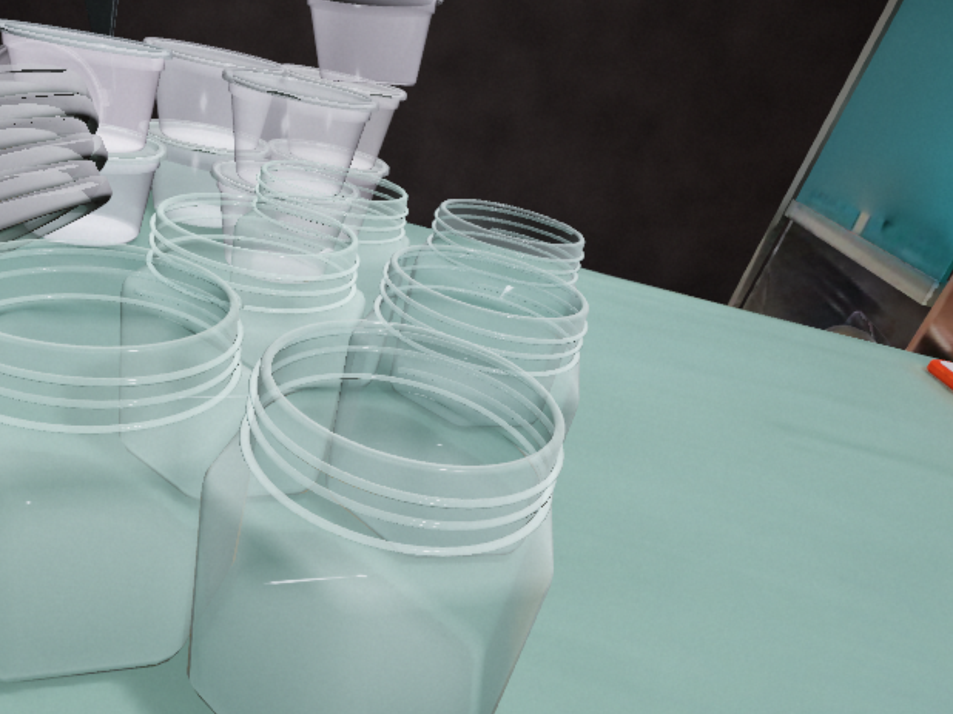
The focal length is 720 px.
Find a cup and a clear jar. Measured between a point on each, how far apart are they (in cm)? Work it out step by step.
Cup: pixel (384, 54), depth ≈ 36.5 cm
Clear jar: pixel (393, 449), depth ≈ 16.3 cm
Gap across the image ≈ 18.2 cm
Depth gap = 36.5 - 16.3 = 20.2 cm
Distance = sqrt(gap across the image^2 + depth gap^2) = sqrt(18.2^2 + 20.2^2) = 27.2 cm
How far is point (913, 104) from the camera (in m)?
0.718
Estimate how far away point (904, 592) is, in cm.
22.0
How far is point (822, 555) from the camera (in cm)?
22.9
